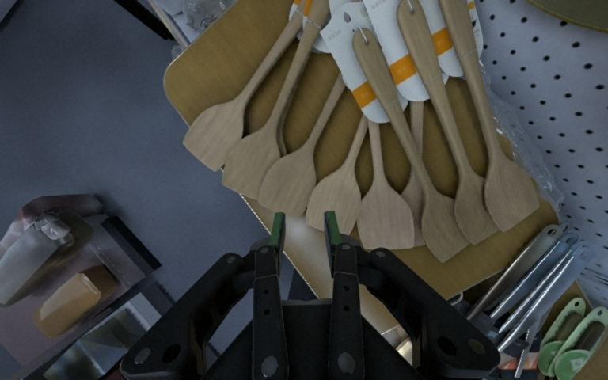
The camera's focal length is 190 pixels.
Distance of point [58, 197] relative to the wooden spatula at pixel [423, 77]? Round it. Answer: ~142 centimetres
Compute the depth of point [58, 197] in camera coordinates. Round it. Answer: ~87 centimetres
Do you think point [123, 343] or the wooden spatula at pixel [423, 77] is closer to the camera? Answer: the wooden spatula at pixel [423, 77]
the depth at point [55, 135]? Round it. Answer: ~99 centimetres
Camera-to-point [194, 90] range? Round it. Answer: ~31 centimetres
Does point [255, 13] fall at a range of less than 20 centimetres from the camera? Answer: no
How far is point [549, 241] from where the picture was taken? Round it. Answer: ~29 centimetres
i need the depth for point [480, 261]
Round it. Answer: ~32 centimetres
